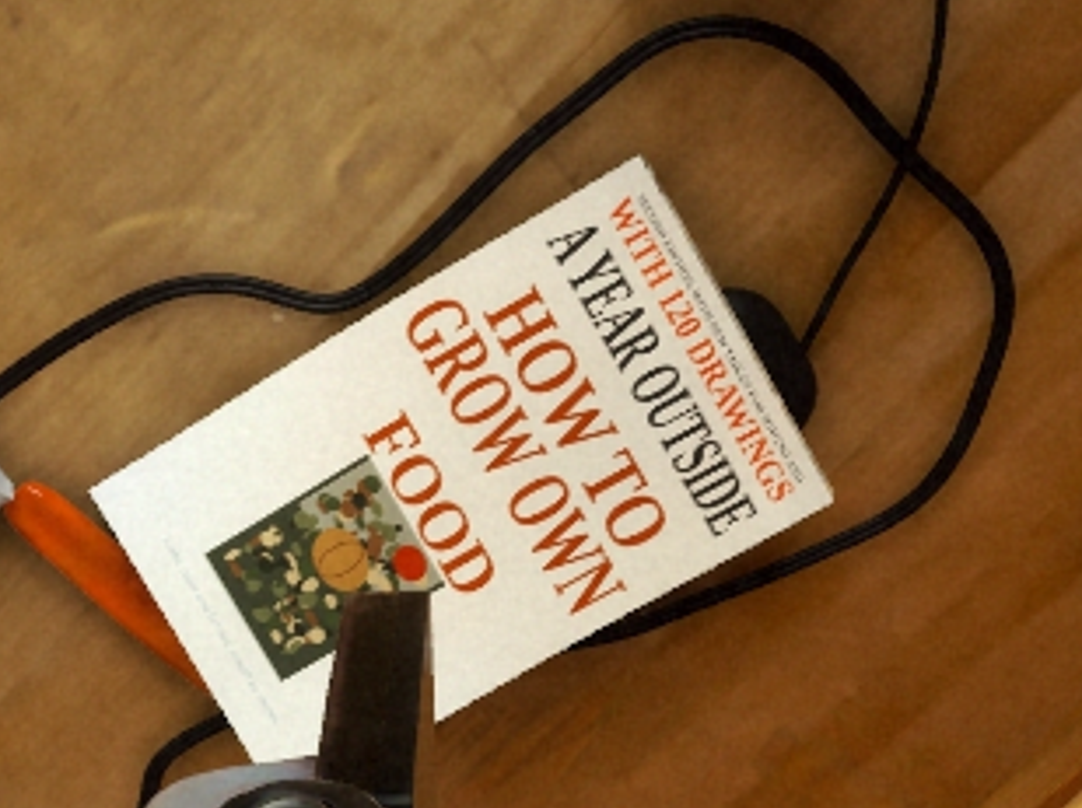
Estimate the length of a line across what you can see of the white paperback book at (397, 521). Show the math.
True span: about 17.8 cm
Endpoints: (182, 644), (741, 325)
Span in the image = sqrt((741 - 182)^2 + (644 - 325)^2) = 644 px
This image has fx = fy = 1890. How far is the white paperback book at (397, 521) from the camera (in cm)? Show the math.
Distance from the camera = focal length * true span / span in the image = 1890 * 17.8 / 644 = 52.2 cm
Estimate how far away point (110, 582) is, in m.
0.539
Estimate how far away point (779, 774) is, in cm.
60.5
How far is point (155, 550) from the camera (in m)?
0.523
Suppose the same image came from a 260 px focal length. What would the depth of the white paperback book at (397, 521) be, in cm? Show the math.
Distance from the camera = focal length * true span / span in the image = 260 * 17.8 / 644 = 7.2 cm
